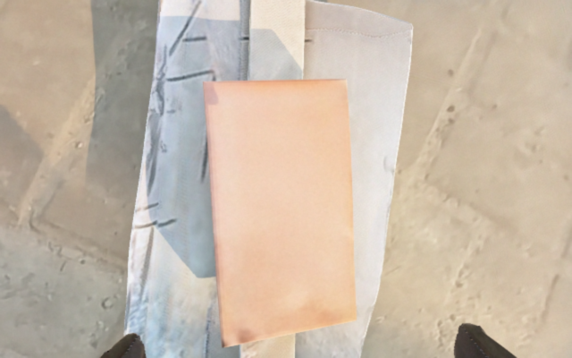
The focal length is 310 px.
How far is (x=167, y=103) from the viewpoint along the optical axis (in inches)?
9.07

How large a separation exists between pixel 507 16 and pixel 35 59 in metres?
0.499

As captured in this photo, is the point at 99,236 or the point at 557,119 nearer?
the point at 99,236

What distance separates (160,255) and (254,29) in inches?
6.93

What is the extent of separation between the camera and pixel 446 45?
35.5 cm

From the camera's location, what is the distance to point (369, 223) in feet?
0.832

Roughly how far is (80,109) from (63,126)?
0.83 inches

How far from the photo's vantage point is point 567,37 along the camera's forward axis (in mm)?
389

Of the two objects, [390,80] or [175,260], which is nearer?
[175,260]

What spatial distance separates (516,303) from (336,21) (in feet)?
1.248

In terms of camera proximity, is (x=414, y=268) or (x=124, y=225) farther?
(x=414, y=268)

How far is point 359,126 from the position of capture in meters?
0.250

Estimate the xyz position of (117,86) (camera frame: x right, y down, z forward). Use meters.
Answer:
(-0.155, -0.085, 0.290)

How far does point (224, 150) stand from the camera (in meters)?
0.171

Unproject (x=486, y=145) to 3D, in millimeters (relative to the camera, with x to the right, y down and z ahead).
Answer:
(234, -39, 366)

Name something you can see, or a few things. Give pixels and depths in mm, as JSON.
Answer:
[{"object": "orange brick", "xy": [290, 177], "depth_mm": 178}]

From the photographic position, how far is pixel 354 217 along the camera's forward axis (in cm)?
25.1

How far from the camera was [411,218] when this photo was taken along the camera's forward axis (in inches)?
13.71
